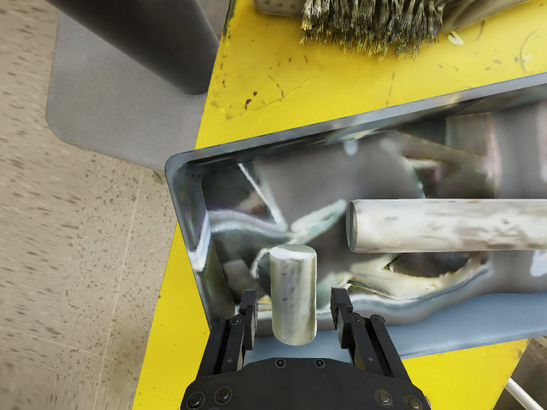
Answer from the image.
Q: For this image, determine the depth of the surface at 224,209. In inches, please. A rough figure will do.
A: 7 in
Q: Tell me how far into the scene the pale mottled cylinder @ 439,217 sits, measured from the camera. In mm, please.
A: 145 mm
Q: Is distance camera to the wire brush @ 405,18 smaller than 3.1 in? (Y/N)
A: N
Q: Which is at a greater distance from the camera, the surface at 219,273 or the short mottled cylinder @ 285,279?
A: The surface at 219,273
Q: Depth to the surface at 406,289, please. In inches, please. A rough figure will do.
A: 7 in
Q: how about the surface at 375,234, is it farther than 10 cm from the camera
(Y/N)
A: Y
